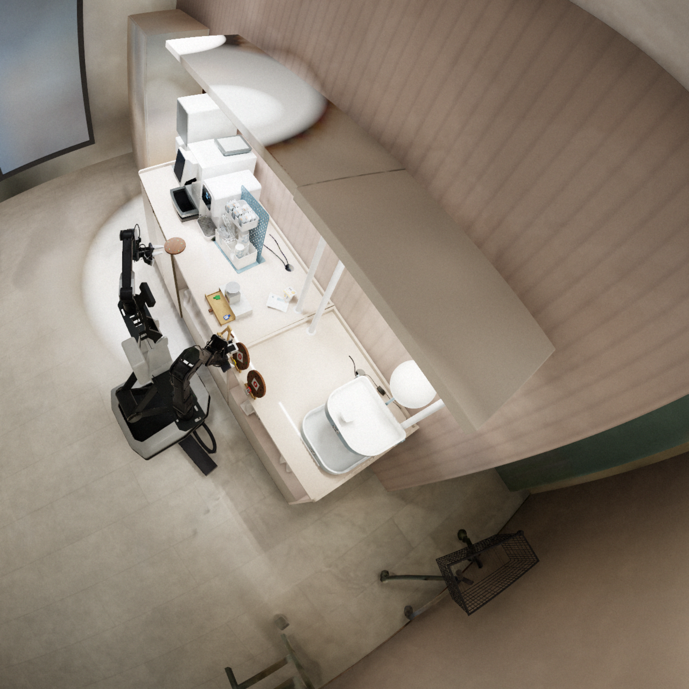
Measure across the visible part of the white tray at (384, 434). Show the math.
Actual span: about 35.1 cm
Edges: (340, 386), (385, 450)
Span in pixels = sqrt((385 - 340)^2 + (450 - 386)^2) = 78 px
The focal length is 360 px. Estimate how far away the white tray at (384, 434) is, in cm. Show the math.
Distance = focal length * actual span / span in pixels = 360 * 35.1 / 78 = 162.0 cm
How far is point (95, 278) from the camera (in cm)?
256.5
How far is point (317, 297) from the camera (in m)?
2.076
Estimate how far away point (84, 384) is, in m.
2.180
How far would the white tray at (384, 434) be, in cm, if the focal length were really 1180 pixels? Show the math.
Distance = focal length * actual span / span in pixels = 1180 * 35.1 / 78 = 531.0 cm
